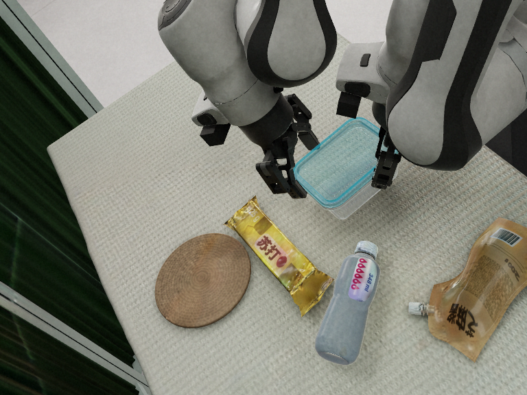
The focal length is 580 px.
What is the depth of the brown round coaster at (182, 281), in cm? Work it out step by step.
Actual size ~ 16.4 cm
Opposite edges: (165, 318), (240, 242)
Apparent size = sqrt((240 - 165)**2 + (318 - 242)**2) = 107 px
Depth = focal length * actual size / apparent size = 580 * 16.4 / 107 = 88.9 cm
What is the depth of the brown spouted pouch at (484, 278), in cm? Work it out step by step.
Actual size ~ 18.3 cm
Opposite edges: (442, 340), (521, 225)
Apparent size = sqrt((521 - 442)**2 + (340 - 225)**2) = 140 px
Depth = focal length * actual size / apparent size = 580 * 18.3 / 140 = 75.8 cm
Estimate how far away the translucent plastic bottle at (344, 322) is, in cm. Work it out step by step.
Actual size ~ 15.1 cm
Opposite edges: (331, 362), (368, 253)
Apparent size = sqrt((368 - 331)**2 + (362 - 253)**2) = 115 px
Depth = focal length * actual size / apparent size = 580 * 15.1 / 115 = 76.2 cm
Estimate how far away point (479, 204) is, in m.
0.824
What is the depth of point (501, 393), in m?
0.675
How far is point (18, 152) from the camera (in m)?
1.310
